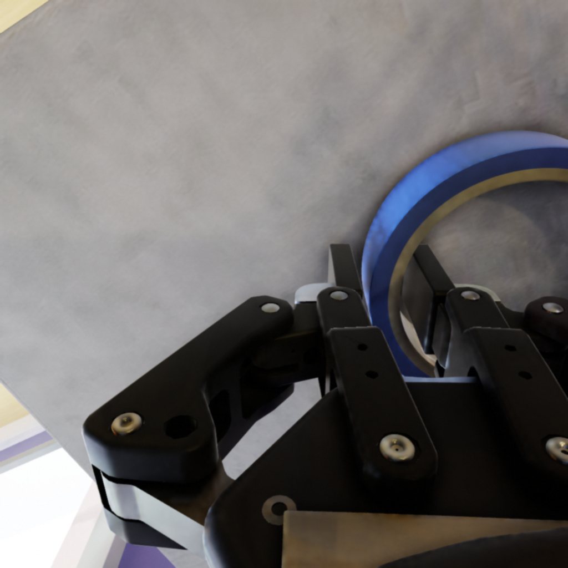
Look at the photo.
2 cm forward along the gripper axis — would that still leave it short of the spot at (x=440, y=17)?
[A] No
[B] Yes
A
Is the target, the spot at (x=131, y=334), left or right of where the fingers are?
[A] right
[B] left
B
How far off is the spot at (x=155, y=77) from the hand's fingertips?
[A] 33 cm
[B] 18 cm
[C] 10 cm
[D] 5 cm
C
Find how much the spot at (x=440, y=17) is above or below the end effector axis, per the wrist camera.
[A] down by 8 cm
[B] up by 8 cm
B
Tell me the along-axis distance from the gripper's tips to the spot at (x=131, y=334).
1 cm.
